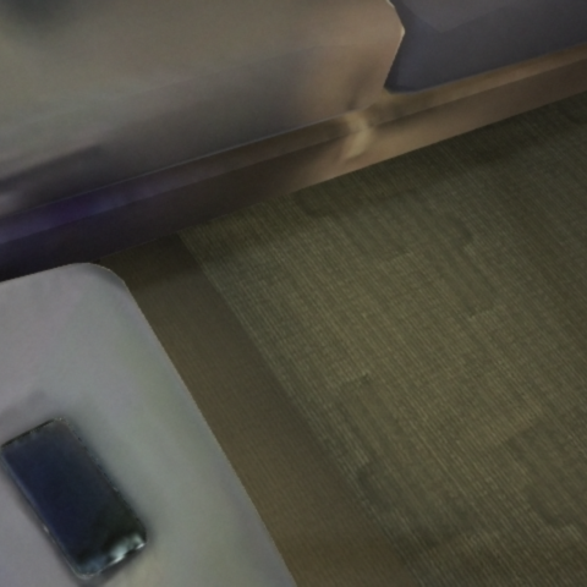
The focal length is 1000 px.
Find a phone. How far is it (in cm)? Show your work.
Position in the image: (55, 489)
Edge pixels: (29, 430), (119, 563)
Size in pixels = sqrt((119 - 29)^2 + (563 - 430)^2) = 161 px
True size: about 16.0 cm
Depth = focal length * true size / size in pixels = 1000 * 16.0 / 161 = 99.4 cm
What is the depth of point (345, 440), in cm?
153.8
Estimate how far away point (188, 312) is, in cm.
164.6
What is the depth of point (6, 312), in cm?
107.6
